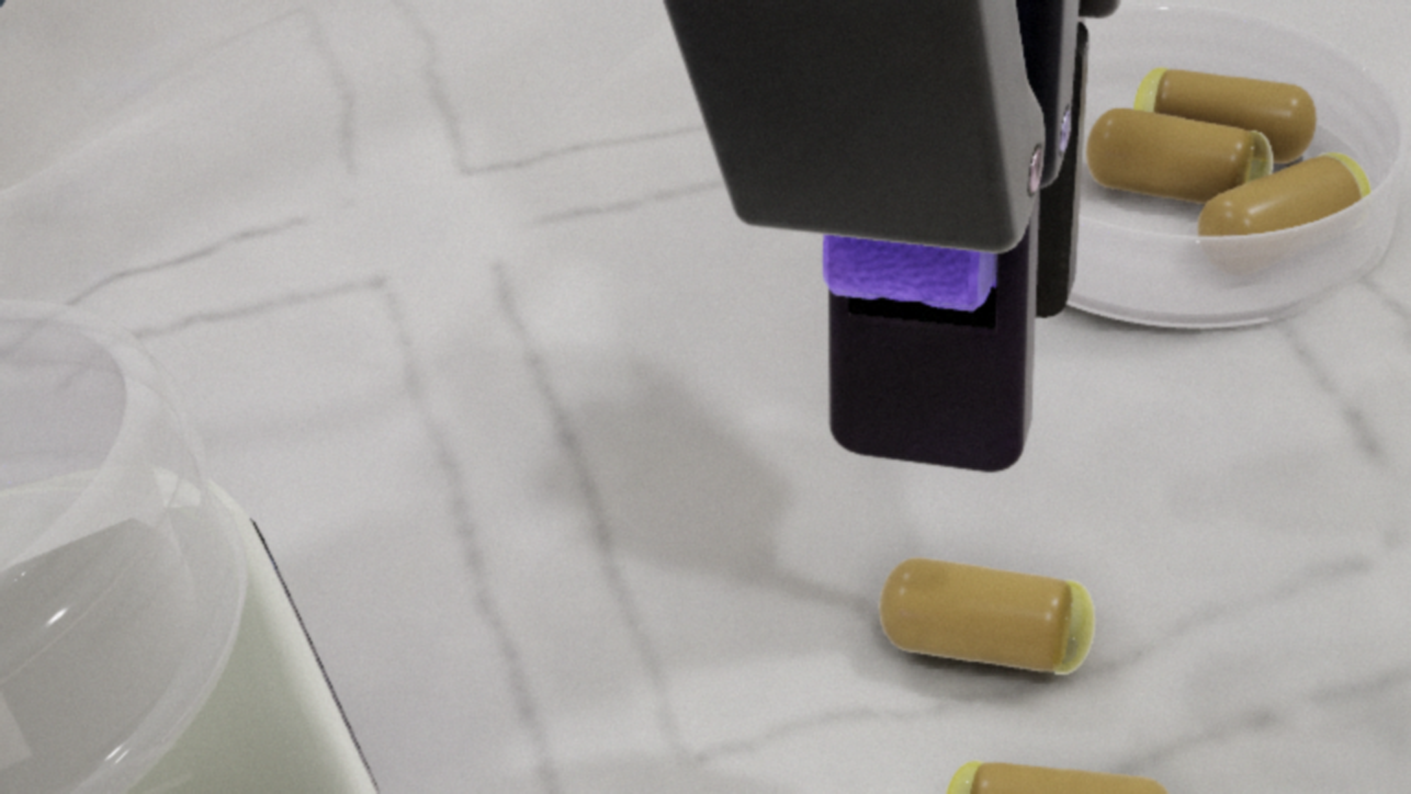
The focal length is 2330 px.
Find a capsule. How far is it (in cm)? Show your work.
Pixel: (1024, 625)
Endpoints: (880, 599), (1094, 631)
Size in pixels = √((1094 − 880)² + (631 − 599)²) = 216 px
Physical size ≈ 2.7 cm
Distance from the camera = focal length × physical size ÷ size in pixels = 2330 × 2.7 ÷ 216 = 29.1 cm
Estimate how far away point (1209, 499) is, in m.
0.312
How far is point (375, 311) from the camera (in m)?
0.354
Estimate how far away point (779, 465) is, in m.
0.326
